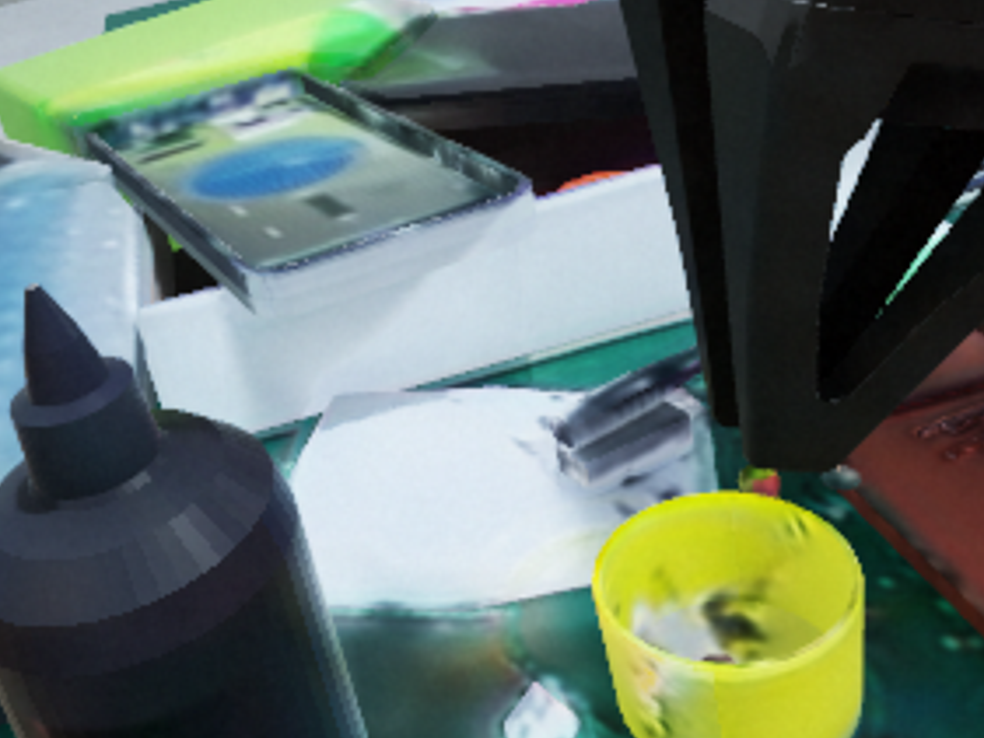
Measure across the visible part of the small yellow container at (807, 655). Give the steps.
True span ~ 3.7 cm
Edge pixels: (603, 638), (861, 638)
Span in pixels = 861 - 603 = 258 px
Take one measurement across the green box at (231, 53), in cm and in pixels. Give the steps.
True span ~ 17.0 cm
Edge pixels: (0, 121), (416, 0)
Span in pixels = sqrt((416 - 0)**2 + (121 - 0)**2) = 433 px
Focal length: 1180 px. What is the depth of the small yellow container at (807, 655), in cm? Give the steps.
Distance = focal length * true span / span in pixels = 1180 * 3.7 / 258 = 16.9 cm
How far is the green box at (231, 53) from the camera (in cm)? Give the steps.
Distance = focal length * true span / span in pixels = 1180 * 17.0 / 433 = 46.3 cm
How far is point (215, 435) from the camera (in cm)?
14.8
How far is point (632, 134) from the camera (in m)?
0.413
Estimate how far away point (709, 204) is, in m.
0.178
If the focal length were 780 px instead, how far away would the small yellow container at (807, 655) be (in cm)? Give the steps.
Distance = focal length * true span / span in pixels = 780 * 3.7 / 258 = 11.2 cm
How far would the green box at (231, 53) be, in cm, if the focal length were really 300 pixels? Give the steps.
Distance = focal length * true span / span in pixels = 300 * 17.0 / 433 = 11.8 cm
